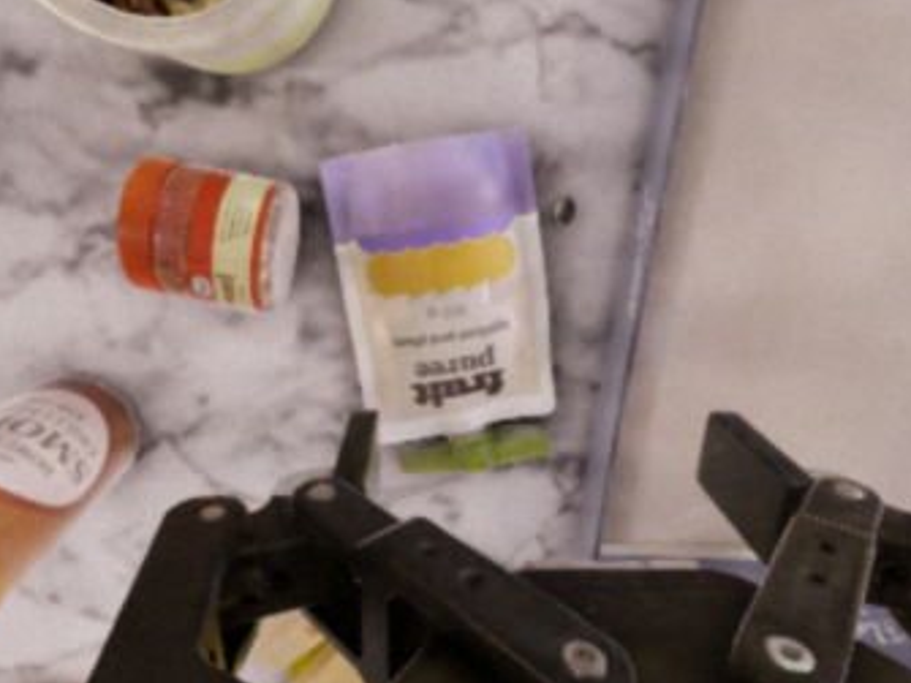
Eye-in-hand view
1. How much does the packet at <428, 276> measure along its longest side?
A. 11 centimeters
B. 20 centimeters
A.
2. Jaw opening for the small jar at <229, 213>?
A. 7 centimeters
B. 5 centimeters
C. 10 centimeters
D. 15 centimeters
B.
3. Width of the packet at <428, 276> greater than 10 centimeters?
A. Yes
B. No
B.
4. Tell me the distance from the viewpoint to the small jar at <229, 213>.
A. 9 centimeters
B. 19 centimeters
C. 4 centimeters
B.
